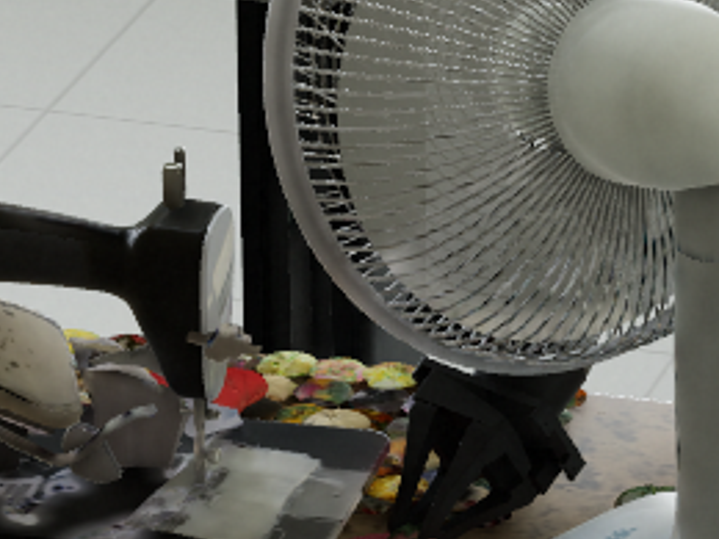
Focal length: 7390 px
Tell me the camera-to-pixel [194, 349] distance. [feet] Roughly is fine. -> 14
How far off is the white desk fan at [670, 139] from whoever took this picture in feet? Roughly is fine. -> 13
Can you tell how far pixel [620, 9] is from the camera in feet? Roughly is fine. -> 13
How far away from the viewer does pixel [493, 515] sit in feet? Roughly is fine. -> 14
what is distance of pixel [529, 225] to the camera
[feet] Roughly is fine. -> 14
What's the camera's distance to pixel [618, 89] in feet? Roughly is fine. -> 13
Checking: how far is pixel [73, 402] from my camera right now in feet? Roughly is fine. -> 14
